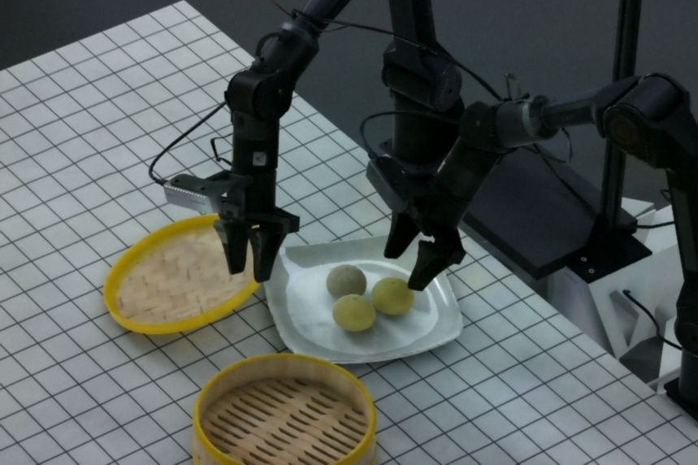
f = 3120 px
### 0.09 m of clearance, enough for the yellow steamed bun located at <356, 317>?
yes

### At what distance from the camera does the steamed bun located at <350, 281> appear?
3.98 m

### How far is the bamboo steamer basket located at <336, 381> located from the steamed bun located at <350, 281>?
0.20 m

